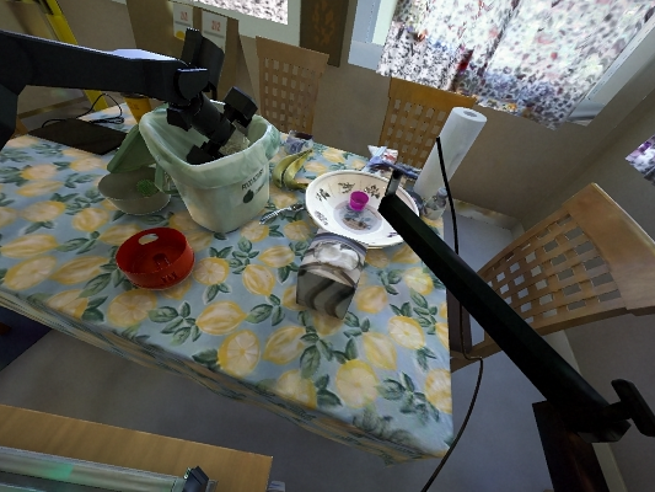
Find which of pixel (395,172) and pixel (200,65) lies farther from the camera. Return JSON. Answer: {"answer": "pixel (200,65)"}
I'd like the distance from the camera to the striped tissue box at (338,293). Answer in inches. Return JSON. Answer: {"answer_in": 17.2}
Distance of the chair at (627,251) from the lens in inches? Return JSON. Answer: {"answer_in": 21.9}
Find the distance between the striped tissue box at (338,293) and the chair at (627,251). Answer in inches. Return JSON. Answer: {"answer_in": 28.3}
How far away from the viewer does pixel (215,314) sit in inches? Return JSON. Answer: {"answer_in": 18.9}
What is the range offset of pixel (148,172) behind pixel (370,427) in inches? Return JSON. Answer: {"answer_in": 10.6}
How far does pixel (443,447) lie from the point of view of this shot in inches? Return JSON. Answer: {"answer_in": 15.2}
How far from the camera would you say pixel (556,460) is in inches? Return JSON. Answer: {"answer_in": 6.7}
